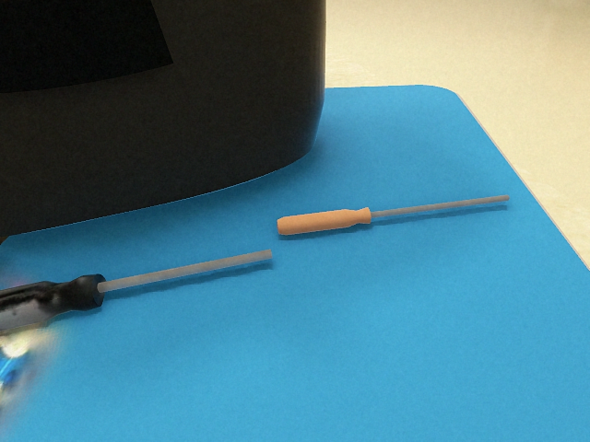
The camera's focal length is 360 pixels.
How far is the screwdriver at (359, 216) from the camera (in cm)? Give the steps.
Real span ≈ 17.0 cm
Edges: (276, 227), (509, 197)
Apparent span = √((509 − 276)² + (227 − 197)²) = 235 px
Distance from the camera = focal length × real span ÷ apparent span = 360 × 17.0 ÷ 235 = 26.0 cm
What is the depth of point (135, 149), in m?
0.24
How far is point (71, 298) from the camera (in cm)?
20.5
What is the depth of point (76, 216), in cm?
26.3
